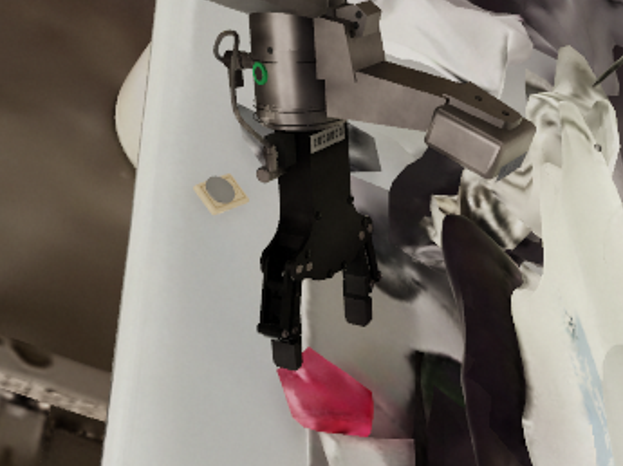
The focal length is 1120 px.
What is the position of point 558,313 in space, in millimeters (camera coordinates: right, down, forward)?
(158, 51, 707)

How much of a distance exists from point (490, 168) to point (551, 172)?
14.4 centimetres

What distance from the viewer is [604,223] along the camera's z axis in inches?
26.16

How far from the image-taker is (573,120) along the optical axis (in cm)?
70.2

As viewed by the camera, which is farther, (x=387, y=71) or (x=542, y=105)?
(x=542, y=105)

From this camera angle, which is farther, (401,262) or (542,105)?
(401,262)

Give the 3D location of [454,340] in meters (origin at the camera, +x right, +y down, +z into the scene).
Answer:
(0.111, 0.084, 0.869)

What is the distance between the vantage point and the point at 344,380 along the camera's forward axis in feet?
2.506

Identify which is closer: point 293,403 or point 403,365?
point 293,403

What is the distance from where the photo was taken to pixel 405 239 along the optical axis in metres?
0.880

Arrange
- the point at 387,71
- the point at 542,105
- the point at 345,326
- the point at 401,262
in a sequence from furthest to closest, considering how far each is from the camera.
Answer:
the point at 401,262 > the point at 345,326 > the point at 542,105 > the point at 387,71

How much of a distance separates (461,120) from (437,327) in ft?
0.969

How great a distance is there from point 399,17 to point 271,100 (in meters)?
0.364

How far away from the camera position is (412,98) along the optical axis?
2.044 ft

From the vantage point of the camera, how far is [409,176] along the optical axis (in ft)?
3.059

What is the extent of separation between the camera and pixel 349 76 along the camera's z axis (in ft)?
2.100

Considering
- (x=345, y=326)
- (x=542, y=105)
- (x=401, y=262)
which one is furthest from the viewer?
(x=401, y=262)

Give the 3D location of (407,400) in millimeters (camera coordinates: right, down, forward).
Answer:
(69, 120, 801)

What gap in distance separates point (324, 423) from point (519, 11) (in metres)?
0.605

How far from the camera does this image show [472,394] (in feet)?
2.217

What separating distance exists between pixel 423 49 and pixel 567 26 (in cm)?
22.6

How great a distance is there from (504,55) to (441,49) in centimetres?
6.0

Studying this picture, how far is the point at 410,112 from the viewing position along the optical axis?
626 millimetres
